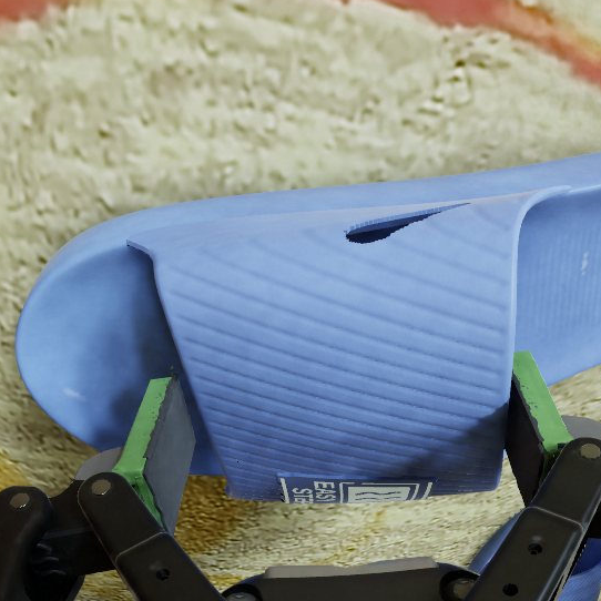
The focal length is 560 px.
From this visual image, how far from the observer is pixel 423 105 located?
0.177m

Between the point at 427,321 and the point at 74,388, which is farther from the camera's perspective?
the point at 74,388

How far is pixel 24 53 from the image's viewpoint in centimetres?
14.5

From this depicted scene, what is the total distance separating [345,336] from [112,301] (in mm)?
81

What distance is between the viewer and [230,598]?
88 mm

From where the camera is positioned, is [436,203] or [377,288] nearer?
[377,288]

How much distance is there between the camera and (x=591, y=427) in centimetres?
11.4

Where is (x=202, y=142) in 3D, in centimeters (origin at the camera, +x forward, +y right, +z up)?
(17.0, -3.1, 4.9)

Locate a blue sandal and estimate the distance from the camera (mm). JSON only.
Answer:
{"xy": [356, 283], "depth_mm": 133}

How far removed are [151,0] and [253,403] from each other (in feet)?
0.391

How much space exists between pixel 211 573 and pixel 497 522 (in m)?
0.168

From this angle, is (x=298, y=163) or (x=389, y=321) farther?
(x=298, y=163)

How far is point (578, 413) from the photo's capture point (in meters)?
0.274

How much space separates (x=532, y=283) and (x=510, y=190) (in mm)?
40

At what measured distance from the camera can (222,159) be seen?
0.174 metres

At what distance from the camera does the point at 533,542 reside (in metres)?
0.081

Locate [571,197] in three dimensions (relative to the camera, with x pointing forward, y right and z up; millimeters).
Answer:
(170, 91, 33)

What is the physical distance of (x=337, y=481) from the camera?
158 mm
